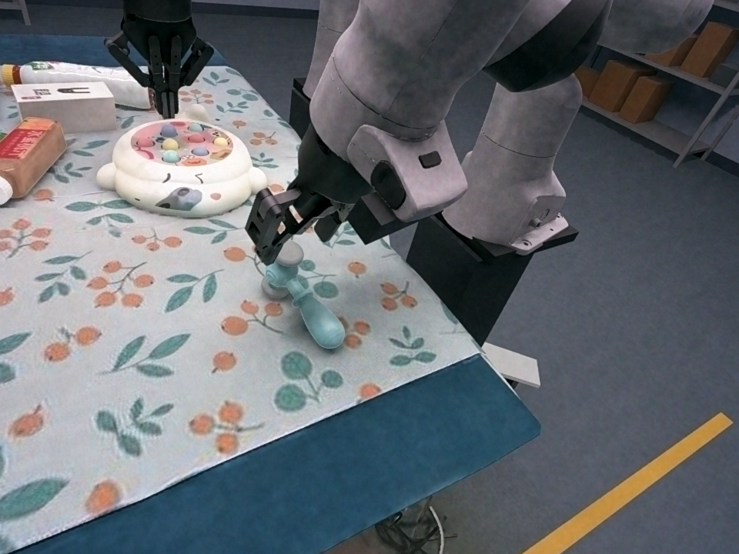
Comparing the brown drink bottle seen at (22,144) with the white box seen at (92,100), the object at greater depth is the white box.
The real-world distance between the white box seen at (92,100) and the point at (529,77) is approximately 26.0 inches.
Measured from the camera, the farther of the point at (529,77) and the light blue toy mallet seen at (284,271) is the light blue toy mallet seen at (284,271).
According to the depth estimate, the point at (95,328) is 18.0 inches from the camera.
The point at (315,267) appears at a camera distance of 23.4 inches.
